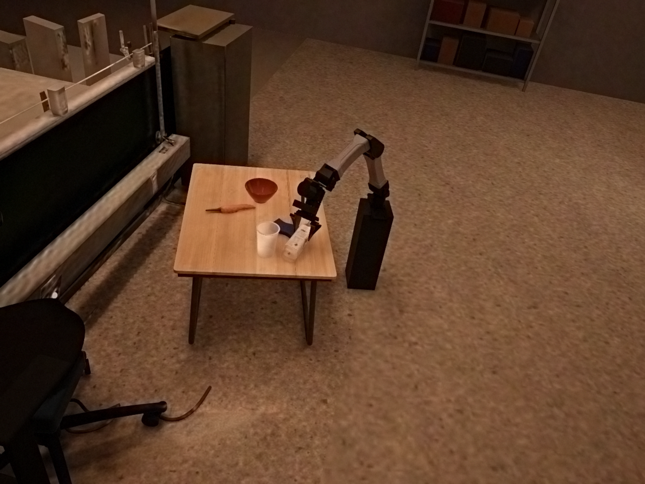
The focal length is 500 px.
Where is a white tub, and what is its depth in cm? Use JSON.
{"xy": [266, 238], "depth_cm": 185.6}
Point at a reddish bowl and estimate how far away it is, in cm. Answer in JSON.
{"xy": [258, 192], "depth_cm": 226.0}
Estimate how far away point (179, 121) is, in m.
2.736
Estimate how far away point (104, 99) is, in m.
2.150
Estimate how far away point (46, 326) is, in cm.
149.7
